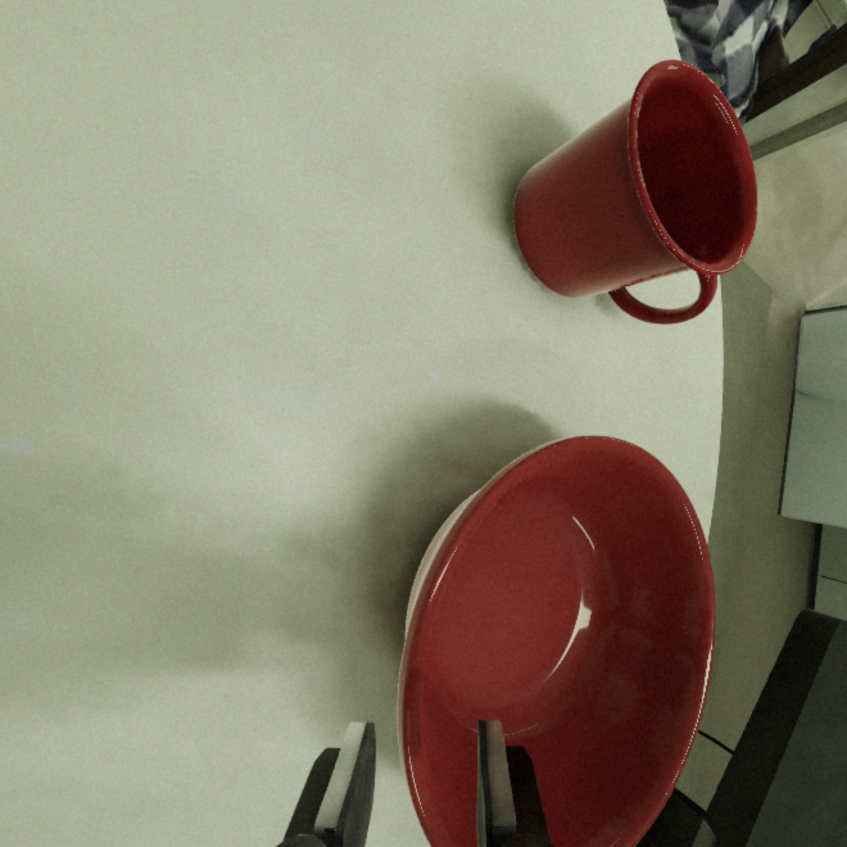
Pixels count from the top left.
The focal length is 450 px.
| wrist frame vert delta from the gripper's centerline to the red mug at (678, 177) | 0.221 meters up |
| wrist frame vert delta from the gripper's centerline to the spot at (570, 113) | 0.278 meters up |
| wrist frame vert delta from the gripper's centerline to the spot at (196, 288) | 0.142 meters up |
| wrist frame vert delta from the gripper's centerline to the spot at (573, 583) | 0.007 meters up |
